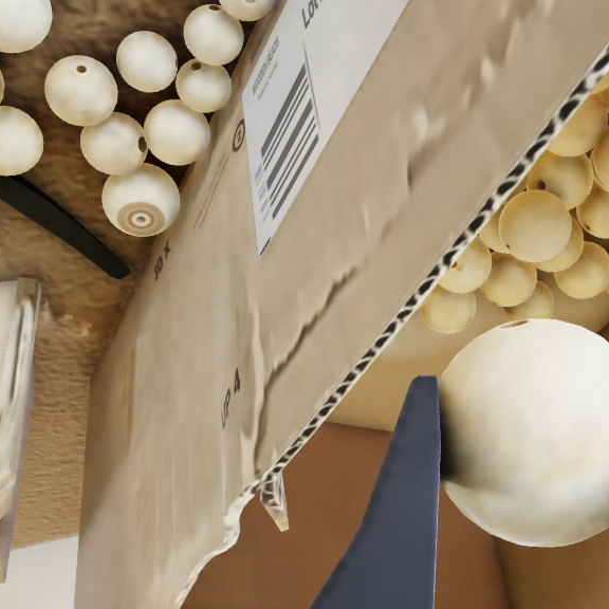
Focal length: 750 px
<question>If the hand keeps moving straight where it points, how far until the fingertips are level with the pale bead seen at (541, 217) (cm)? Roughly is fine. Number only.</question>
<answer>17</answer>
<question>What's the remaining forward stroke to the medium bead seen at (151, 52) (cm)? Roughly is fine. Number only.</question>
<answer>17</answer>
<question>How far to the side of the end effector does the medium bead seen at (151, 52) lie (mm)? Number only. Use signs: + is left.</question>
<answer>+107</answer>
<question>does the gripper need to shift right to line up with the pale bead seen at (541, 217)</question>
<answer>yes</answer>
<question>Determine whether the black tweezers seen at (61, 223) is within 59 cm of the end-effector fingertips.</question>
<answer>yes</answer>
